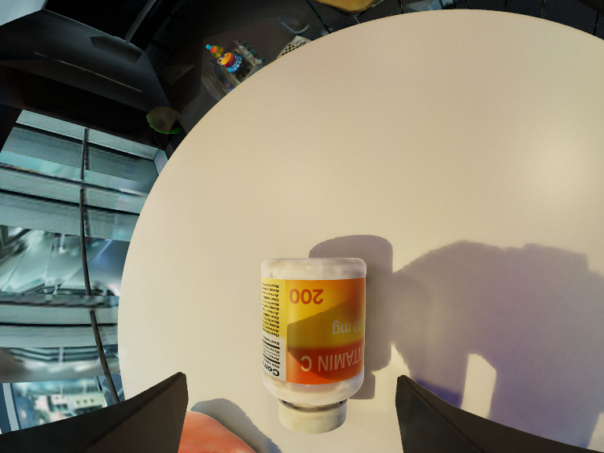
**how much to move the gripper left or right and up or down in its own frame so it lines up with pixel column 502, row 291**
right by 0.104 m and up by 0.029 m

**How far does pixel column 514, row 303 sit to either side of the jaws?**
right by 0.110 m

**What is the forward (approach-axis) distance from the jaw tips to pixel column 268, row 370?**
0.042 m

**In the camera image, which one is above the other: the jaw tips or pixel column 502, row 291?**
pixel column 502, row 291

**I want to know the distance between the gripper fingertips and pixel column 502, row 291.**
0.111 m

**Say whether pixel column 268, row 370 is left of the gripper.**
yes

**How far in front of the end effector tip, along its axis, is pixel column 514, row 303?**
0.020 m

